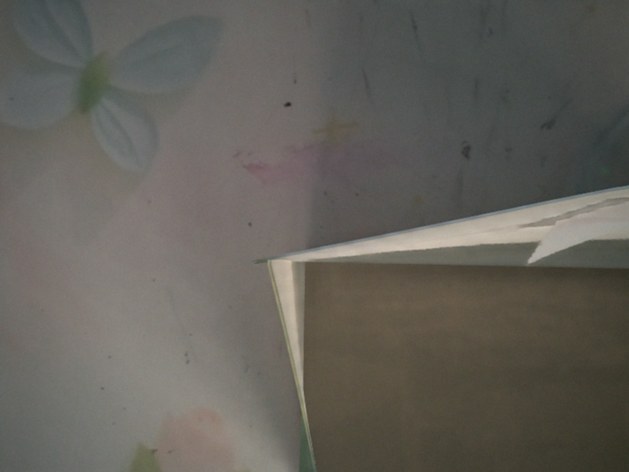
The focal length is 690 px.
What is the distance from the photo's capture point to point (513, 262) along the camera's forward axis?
0.309 metres

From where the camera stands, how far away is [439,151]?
33.7 cm

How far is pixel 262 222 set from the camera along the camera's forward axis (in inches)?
13.32

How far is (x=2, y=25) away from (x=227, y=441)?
23.4 cm

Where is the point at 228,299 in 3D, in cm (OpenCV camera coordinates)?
(-4.2, 3.1, 33.9)

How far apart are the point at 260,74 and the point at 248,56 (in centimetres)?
1.1

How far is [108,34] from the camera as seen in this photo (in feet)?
1.114

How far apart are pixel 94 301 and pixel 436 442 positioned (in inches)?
7.11

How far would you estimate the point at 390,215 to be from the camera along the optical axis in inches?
13.27

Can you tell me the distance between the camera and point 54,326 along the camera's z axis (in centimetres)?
34.1

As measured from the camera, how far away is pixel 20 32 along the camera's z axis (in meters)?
0.340

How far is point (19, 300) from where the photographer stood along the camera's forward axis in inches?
13.42

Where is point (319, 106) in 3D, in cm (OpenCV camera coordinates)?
(0.3, -6.3, 33.8)

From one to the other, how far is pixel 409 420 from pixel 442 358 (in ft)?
0.112

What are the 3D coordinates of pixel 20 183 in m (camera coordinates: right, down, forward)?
(-0.146, -0.026, 0.341)

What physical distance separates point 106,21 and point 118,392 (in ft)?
0.602

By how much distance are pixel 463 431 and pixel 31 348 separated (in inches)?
8.51

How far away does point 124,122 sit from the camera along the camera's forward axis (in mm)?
339
